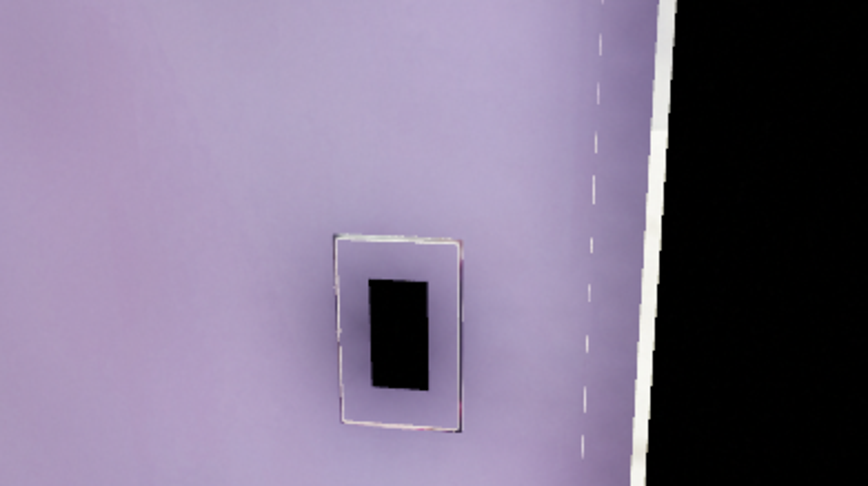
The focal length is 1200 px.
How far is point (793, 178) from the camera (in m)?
0.60
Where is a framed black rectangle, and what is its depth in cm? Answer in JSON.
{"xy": [394, 369], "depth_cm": 74.9}
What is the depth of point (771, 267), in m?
0.62
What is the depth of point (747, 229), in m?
0.62
